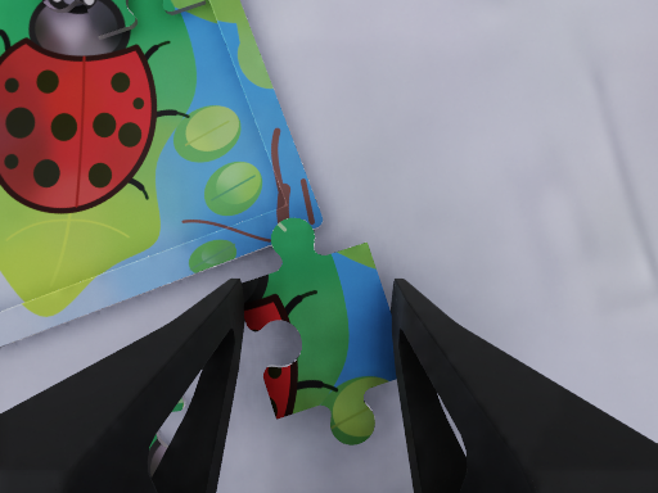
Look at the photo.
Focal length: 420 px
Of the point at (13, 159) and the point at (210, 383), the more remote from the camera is the point at (13, 159).
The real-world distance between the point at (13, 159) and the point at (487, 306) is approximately eighteen centimetres.
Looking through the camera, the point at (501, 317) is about sixteen centimetres away.
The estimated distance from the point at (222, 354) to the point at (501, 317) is eleven centimetres.
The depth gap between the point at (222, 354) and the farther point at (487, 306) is five centimetres.
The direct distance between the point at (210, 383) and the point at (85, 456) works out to six centimetres.
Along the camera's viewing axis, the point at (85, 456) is five centimetres out.
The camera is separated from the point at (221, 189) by fifteen centimetres.
